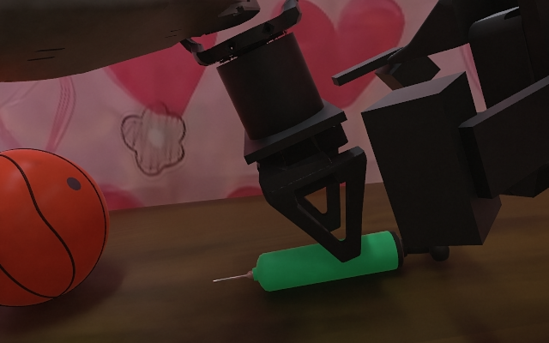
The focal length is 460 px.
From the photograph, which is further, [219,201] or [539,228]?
[219,201]

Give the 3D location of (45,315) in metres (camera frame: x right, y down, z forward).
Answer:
(-0.182, 0.114, 0.362)

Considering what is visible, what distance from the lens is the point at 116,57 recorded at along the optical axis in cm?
24.3

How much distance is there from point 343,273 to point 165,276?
15.9cm

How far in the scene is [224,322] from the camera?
12.42 inches

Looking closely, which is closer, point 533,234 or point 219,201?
point 533,234

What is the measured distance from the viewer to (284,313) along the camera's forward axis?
0.316m

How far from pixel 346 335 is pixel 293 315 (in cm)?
4.3

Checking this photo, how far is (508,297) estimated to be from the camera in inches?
11.69

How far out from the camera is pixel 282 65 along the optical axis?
11.20 inches

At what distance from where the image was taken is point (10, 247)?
0.320 m

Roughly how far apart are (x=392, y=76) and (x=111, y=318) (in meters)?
0.267

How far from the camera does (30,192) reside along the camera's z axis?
331mm

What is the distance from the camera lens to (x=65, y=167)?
14.36 inches

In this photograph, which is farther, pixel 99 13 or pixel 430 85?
pixel 99 13

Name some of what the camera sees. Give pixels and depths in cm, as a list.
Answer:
- green hand pump (301,266): 33.5 cm

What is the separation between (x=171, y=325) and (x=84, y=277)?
0.103 meters

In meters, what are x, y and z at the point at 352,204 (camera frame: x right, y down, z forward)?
(0.051, 0.021, 0.295)
